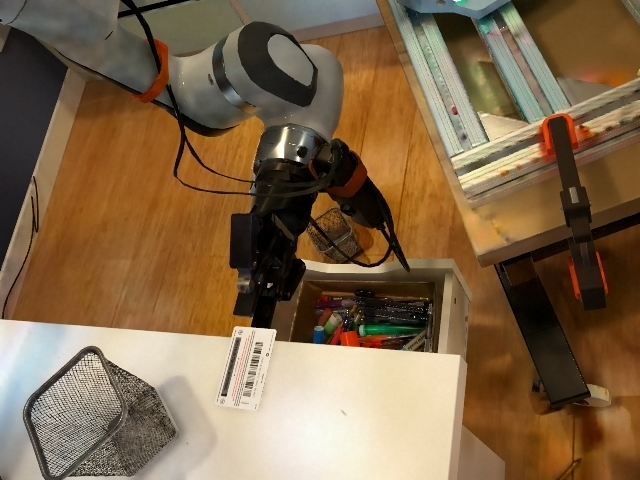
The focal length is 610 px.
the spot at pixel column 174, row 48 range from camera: 208 cm
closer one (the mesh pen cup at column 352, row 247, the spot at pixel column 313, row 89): the spot at pixel column 313, row 89
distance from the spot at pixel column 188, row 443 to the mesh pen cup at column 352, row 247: 94 cm
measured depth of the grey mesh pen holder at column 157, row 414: 61 cm
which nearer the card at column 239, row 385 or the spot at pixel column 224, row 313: the card at column 239, row 385
